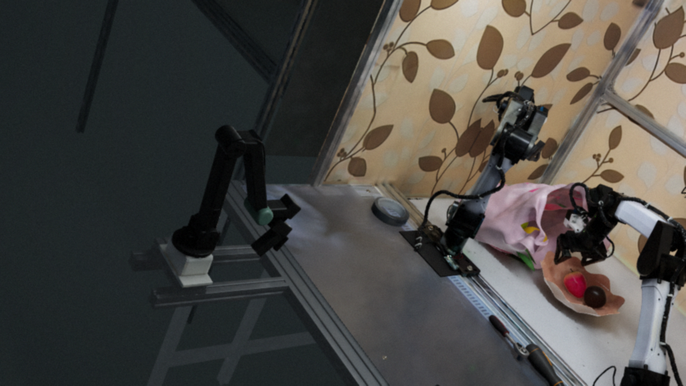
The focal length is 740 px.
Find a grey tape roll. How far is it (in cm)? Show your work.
Position in the image: (404, 216)
Edges: (373, 203), (407, 220)
Span in the image = sqrt((407 - 373)^2 + (220 - 203)^2) = 38 px
Physical span ≈ 10.2 cm
Depth = focal length * physical span / span in the image = 740 * 10.2 / 38 = 198.6 cm
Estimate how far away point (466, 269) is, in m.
1.894
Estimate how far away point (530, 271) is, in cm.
206.2
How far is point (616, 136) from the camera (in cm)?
243.3
